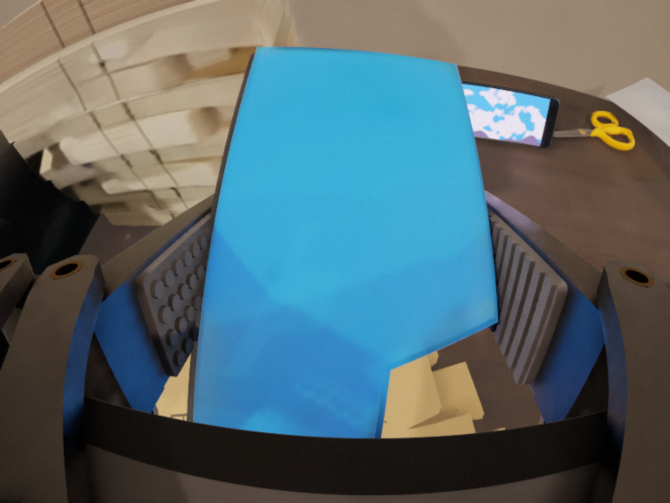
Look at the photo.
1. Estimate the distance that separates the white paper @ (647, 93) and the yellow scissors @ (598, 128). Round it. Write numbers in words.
Twenty-one centimetres.
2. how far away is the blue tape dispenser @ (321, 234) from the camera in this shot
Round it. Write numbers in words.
Seven centimetres.
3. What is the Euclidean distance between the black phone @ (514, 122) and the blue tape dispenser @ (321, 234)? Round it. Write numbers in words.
Forty-three centimetres.
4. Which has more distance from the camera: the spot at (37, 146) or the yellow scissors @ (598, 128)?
The yellow scissors @ (598, 128).
